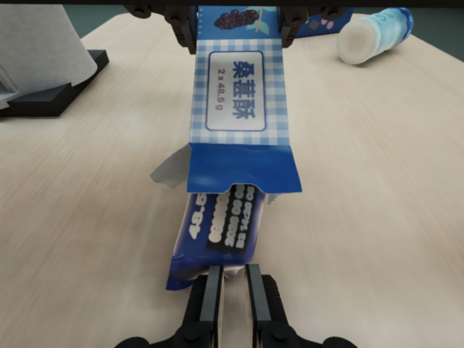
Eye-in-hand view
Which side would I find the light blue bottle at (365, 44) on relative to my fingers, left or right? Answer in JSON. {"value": "right"}
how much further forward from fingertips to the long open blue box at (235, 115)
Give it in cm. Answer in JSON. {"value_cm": 3.5}
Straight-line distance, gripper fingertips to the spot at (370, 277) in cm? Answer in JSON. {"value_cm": 8.8}
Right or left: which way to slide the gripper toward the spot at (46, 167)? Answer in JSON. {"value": "left"}
